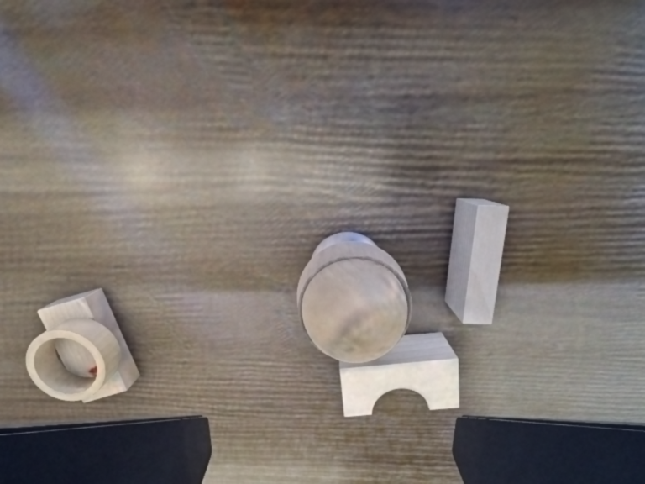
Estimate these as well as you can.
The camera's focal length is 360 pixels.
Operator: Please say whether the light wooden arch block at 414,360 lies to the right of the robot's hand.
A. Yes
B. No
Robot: A
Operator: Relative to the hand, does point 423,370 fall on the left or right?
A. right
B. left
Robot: A
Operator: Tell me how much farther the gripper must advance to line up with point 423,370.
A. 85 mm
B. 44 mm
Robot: A
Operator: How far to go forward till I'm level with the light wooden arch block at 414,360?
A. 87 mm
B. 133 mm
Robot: A
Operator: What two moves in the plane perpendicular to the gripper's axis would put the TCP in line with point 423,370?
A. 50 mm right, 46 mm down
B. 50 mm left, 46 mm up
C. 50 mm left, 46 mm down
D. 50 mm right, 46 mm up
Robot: A
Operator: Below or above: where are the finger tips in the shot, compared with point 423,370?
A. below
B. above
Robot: A
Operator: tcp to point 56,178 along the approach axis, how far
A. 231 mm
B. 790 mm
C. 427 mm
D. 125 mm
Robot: D
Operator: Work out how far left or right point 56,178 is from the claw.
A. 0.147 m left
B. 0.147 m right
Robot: A
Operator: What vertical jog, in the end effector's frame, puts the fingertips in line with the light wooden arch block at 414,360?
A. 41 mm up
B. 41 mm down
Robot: B
